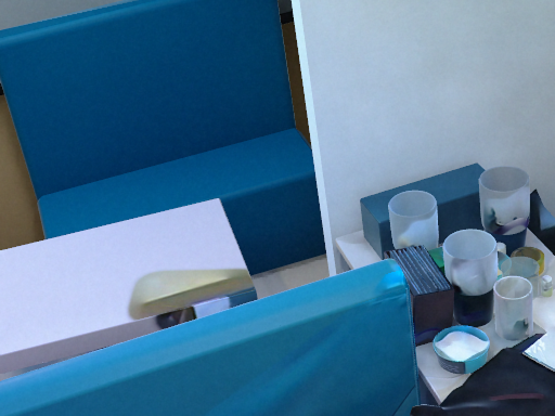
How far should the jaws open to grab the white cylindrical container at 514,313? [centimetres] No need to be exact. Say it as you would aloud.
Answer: ten centimetres
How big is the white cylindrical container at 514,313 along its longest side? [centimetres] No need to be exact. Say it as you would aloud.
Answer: seventeen centimetres
